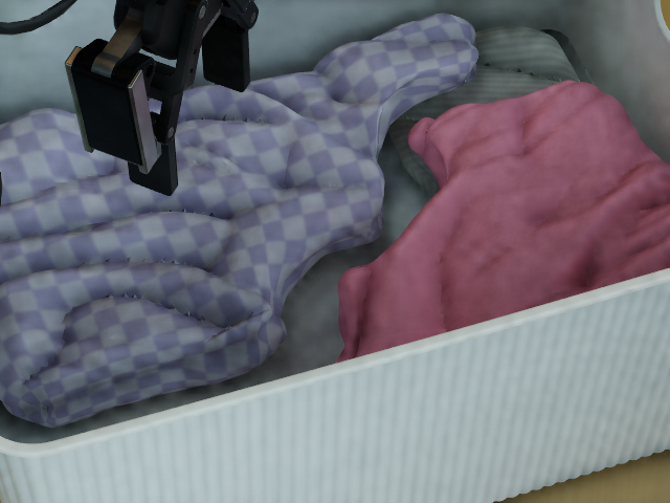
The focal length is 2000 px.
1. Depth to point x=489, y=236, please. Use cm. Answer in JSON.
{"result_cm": 95.3}
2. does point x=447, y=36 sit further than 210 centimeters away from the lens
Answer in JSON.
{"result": false}
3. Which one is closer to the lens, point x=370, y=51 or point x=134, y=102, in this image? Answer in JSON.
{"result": "point x=134, y=102"}
